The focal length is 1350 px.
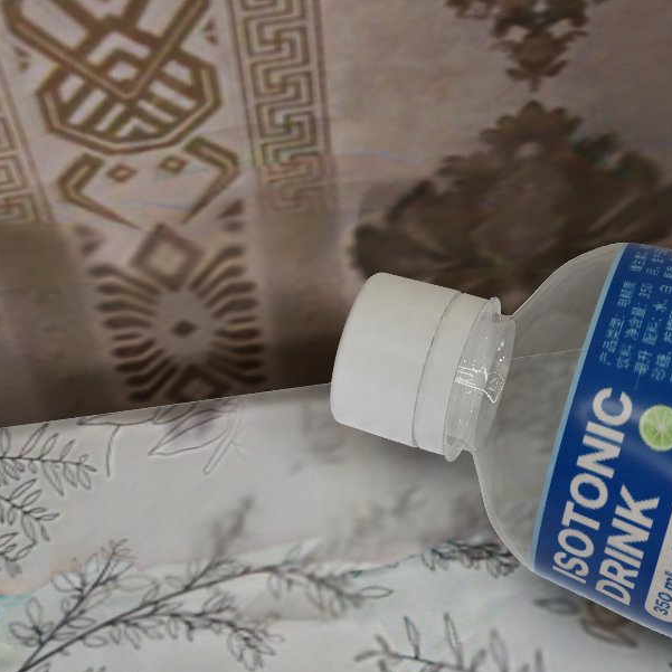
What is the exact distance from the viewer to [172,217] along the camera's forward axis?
257 mm

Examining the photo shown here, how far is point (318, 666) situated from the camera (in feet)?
0.814

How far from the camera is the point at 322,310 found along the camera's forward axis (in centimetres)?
28.7

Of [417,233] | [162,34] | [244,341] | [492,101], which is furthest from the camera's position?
[244,341]

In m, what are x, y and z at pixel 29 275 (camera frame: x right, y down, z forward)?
(-0.060, -0.012, 0.264)

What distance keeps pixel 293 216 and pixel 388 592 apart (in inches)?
2.91

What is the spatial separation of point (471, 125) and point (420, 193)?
0.062 ft

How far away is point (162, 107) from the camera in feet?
0.767

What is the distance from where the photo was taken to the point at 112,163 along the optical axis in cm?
24.3

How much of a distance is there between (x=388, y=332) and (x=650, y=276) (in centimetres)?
4.5

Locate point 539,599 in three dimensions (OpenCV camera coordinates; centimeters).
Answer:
(3.8, 4.9, 25.4)

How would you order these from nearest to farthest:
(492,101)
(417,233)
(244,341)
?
(492,101) → (417,233) → (244,341)

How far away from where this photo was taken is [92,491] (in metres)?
0.272

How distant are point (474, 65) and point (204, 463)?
9.6cm

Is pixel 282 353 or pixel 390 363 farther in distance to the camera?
pixel 282 353

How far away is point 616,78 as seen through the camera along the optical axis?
0.245 m

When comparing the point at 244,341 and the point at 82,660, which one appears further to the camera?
the point at 244,341

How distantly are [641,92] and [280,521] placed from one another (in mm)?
106

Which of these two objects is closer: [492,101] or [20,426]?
[492,101]

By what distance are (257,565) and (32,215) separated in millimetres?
79

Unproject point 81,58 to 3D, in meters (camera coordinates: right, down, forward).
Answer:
(-0.042, -0.046, 0.223)

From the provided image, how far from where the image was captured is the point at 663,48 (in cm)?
24.1

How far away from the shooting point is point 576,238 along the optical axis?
0.921 ft
